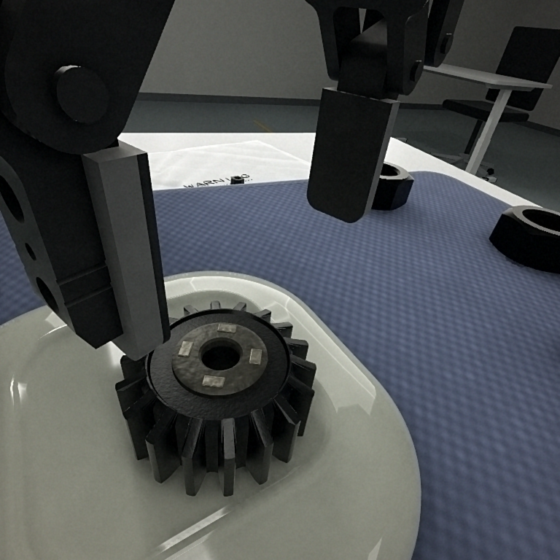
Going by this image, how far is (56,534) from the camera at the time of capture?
7.8 centimetres

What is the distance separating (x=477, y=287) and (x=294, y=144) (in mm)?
393

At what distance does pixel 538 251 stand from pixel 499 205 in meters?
0.12

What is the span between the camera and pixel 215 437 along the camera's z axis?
3.15 inches

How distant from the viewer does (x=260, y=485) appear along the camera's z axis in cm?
9.1

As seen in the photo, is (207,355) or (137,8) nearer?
(137,8)

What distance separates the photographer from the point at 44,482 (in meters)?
0.09

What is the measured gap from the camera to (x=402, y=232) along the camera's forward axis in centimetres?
27.1

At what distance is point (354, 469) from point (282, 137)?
1.779 ft

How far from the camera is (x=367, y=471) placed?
0.10m

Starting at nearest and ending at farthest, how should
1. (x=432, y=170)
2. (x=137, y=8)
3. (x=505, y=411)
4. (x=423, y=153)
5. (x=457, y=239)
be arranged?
(x=137, y=8)
(x=505, y=411)
(x=457, y=239)
(x=432, y=170)
(x=423, y=153)

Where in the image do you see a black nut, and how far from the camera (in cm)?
[523, 243], 24.2 cm

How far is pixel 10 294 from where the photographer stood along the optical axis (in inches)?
6.71

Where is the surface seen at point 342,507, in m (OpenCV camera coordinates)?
(0.016, 0.058, 0.090)

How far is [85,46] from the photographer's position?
34mm

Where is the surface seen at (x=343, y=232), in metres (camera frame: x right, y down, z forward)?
(0.047, -0.035, 0.261)

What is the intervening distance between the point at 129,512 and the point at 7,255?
175mm

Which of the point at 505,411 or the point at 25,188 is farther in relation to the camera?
the point at 505,411
